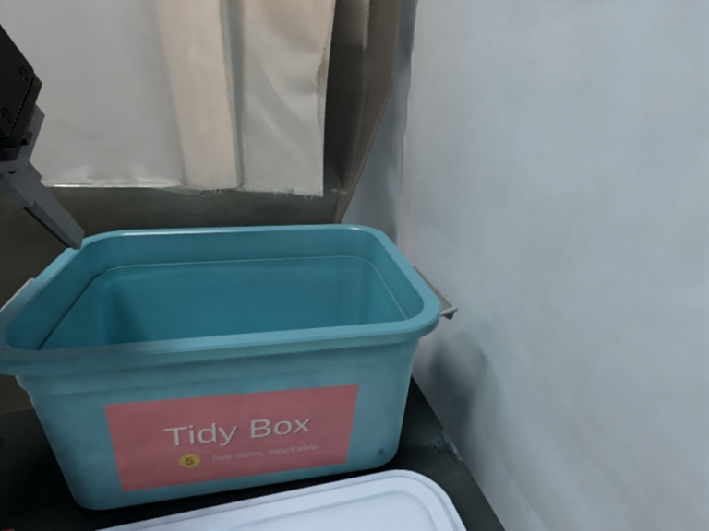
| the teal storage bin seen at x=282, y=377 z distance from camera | 0.265 m |
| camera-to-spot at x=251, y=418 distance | 0.276 m |
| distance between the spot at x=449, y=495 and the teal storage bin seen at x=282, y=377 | 0.162 m |
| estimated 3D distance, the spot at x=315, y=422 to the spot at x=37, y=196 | 0.212 m |
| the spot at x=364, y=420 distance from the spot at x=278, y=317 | 0.170 m |
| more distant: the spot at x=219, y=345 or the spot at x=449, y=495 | The spot at x=449, y=495 |
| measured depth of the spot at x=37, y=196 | 0.222 m |
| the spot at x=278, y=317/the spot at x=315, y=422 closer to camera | The spot at x=315, y=422 |
